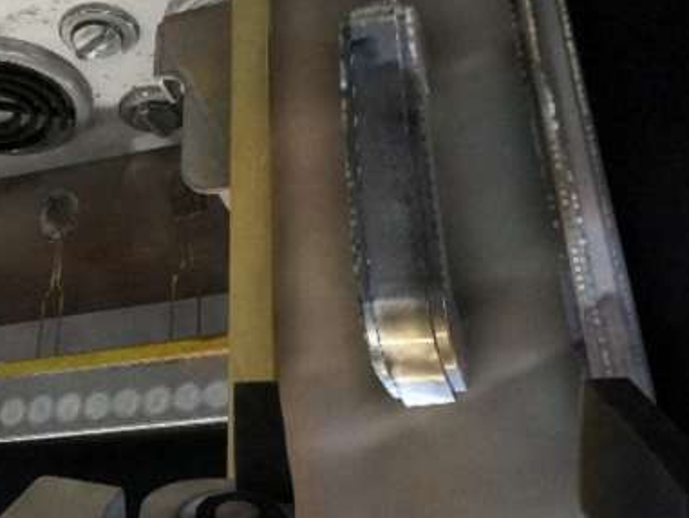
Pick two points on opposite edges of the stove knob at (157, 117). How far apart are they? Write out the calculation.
Actual size ≈ 3.5 cm
Endpoints: (132, 106), (175, 125)
Apparent size = sqrt((175 - 132)^2 + (125 - 106)^2) = 47 px
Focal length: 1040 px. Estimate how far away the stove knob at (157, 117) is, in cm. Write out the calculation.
Distance = focal length * actual size / apparent size = 1040 * 3.5 / 47 = 77.4 cm
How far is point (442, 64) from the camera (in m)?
0.293
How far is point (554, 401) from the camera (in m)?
0.234
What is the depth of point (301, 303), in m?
0.269
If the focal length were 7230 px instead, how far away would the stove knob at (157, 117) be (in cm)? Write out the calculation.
Distance = focal length * actual size / apparent size = 7230 * 3.5 / 47 = 538.4 cm
